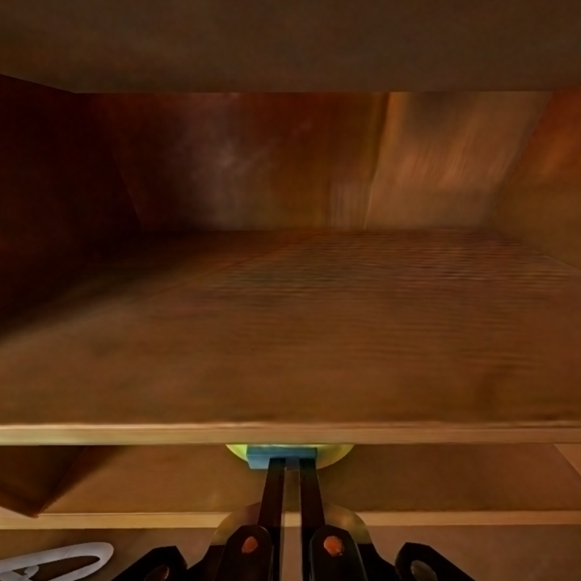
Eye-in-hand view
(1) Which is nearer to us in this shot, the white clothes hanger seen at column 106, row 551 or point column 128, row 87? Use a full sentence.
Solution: For the white clothes hanger seen at column 106, row 551 versus point column 128, row 87, closer to the camera is point column 128, row 87.
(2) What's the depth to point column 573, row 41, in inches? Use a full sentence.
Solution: The distance from the camera to point column 573, row 41 is 2.4 in.
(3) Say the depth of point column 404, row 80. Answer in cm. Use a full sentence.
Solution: Point column 404, row 80 appears at a camera distance of 9.7 cm.
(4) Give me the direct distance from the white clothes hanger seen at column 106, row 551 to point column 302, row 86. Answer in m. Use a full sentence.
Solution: The distance of the white clothes hanger seen at column 106, row 551 from point column 302, row 86 is about 0.351 m.
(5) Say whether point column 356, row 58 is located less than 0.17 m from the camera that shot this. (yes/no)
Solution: Yes.
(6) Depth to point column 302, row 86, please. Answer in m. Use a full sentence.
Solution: The camera sees point column 302, row 86 at a depth of 0.108 m.
